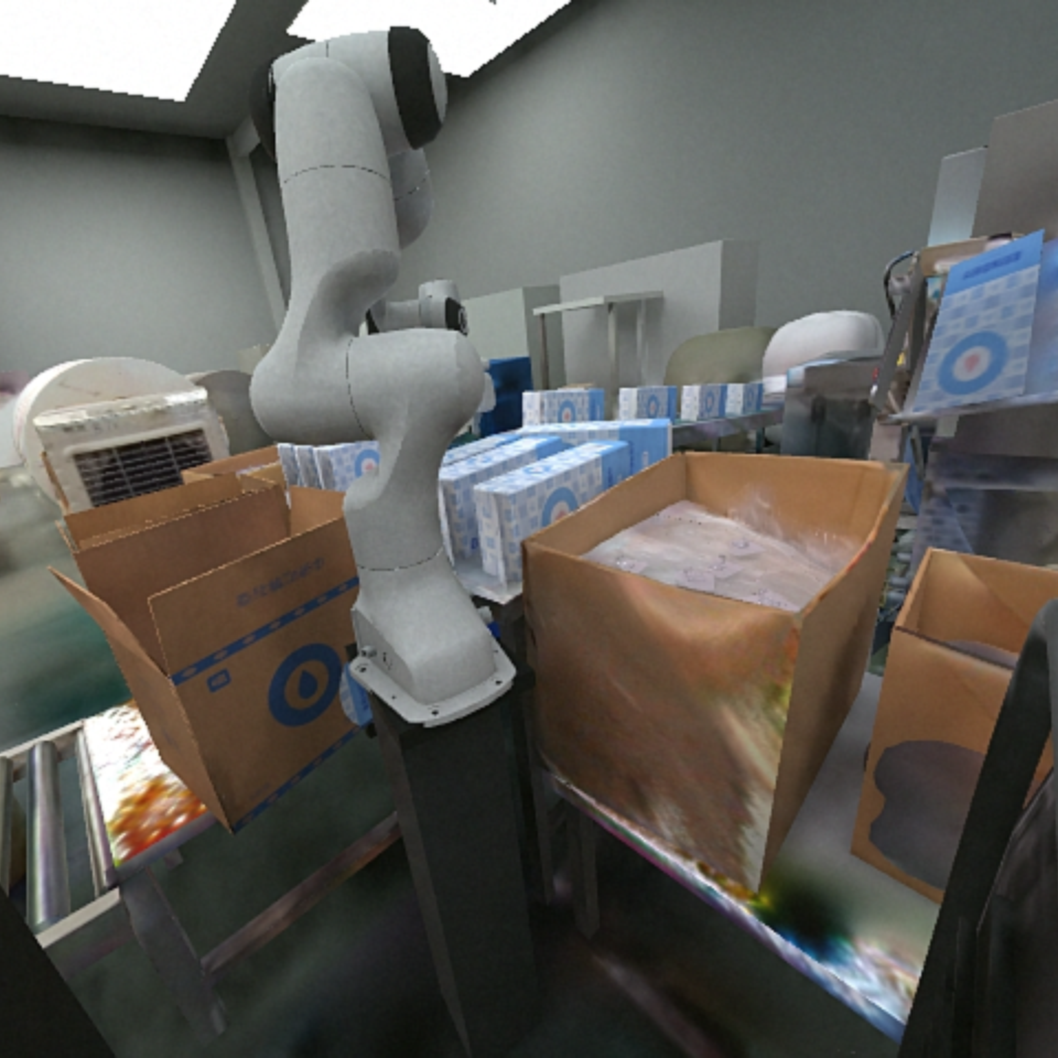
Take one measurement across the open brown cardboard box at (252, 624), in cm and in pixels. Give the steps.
Real size ≈ 53.1 cm
Endpoints: (187, 515), (330, 755)
Size in pixels = sqrt((330 - 187)^2 + (755 - 515)^2) = 279 px
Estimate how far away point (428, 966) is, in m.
1.034
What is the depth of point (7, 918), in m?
0.564
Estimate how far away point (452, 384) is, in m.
0.497
